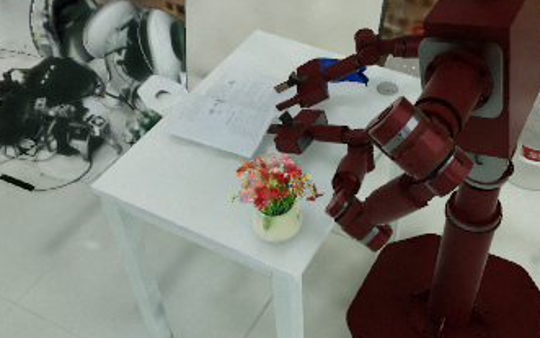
Find the real distance, not the image one, between the point at 327,57 and the cream flower pot near 273,221. In metres, please. -> 0.69 metres.
What is the depth separation between the point at 327,57 and the point at 51,111, the farther of the two? In metres, please. -> 1.02 metres.
How much deeper does the point at 56,75 sit in the image than the point at 457,265? In metres, please. -> 1.50 metres.
is the cream flower pot near 273,221 closer than 1 metre to the camera
(yes/no) -> No.
How far is the point at 291,80 from me, looking through this camera? In metres, please. -> 1.85 metres.
how far between the point at 56,75 and the point at 51,111
In metres, please. -> 0.28 metres.
How far off is the point at 439,74 from the point at 457,265? In metres, please. -> 0.73 metres.
How far away from the viewer does the point at 110,159 sit? In metres, please. -> 2.91 metres.
